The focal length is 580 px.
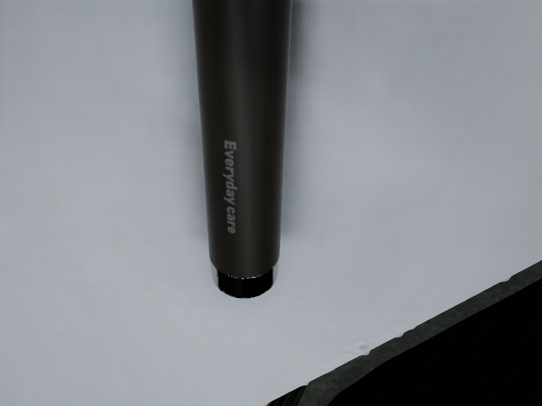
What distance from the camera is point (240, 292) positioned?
150 mm

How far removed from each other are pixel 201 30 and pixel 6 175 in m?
0.08

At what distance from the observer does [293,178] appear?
15.1 cm

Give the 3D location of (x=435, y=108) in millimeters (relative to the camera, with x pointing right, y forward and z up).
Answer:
(38, 134, 22)

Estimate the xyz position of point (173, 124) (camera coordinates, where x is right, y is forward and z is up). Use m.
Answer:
(-0.024, 0.140, 0.019)

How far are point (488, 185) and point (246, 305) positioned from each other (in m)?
0.09

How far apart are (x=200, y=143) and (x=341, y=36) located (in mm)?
44

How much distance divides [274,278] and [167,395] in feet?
0.37

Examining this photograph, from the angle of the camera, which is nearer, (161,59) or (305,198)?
(161,59)

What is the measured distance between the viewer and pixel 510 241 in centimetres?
16.6

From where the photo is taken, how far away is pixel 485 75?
128 mm

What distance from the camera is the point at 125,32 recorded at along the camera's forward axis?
123 millimetres

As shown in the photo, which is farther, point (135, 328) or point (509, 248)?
point (135, 328)

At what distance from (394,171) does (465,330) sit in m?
1.03

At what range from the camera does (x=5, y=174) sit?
152 mm

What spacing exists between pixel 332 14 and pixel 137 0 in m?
0.04

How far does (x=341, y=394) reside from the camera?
1321mm

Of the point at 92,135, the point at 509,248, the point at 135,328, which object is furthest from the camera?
the point at 135,328

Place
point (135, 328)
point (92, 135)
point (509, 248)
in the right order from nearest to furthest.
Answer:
point (92, 135) → point (509, 248) → point (135, 328)

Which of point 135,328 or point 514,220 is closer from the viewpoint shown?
point 514,220

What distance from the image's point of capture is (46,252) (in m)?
0.17

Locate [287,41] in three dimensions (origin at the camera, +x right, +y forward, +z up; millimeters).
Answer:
(3, 109, 31)

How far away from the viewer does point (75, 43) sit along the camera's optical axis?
0.409 ft
